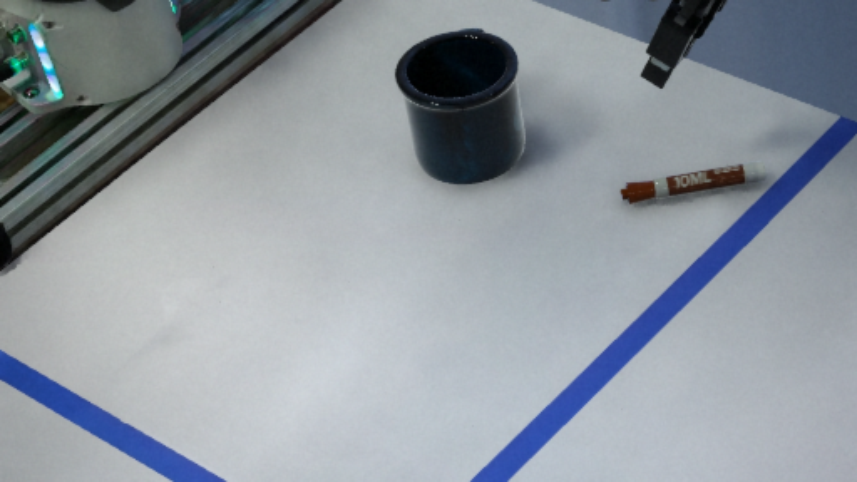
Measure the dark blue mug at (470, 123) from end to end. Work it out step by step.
Real size ≈ 13.2 cm
Opposite edges: (447, 31), (484, 180)
Size in pixels = √((484 - 447)² + (180 - 31)²) = 154 px
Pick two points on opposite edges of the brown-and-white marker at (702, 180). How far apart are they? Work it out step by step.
Real size ≈ 9.2 cm
Opposite edges: (654, 188), (764, 170)
Size in pixels = √((764 - 654)² + (188 - 170)²) = 111 px
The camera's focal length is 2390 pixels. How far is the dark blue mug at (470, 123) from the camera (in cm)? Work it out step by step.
Depth = focal length × real size / size in pixels = 2390 × 13.2 / 154 = 204.9 cm
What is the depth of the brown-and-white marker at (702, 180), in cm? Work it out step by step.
Depth = focal length × real size / size in pixels = 2390 × 9.2 / 111 = 198.1 cm
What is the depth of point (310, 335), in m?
1.932
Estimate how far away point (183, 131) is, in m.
2.156
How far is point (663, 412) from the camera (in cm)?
181.5
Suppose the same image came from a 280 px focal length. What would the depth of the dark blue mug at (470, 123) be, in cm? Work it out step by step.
Depth = focal length × real size / size in pixels = 280 × 13.2 / 154 = 24.0 cm
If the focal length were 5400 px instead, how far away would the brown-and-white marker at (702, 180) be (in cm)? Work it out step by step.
Depth = focal length × real size / size in pixels = 5400 × 9.2 / 111 = 447.6 cm
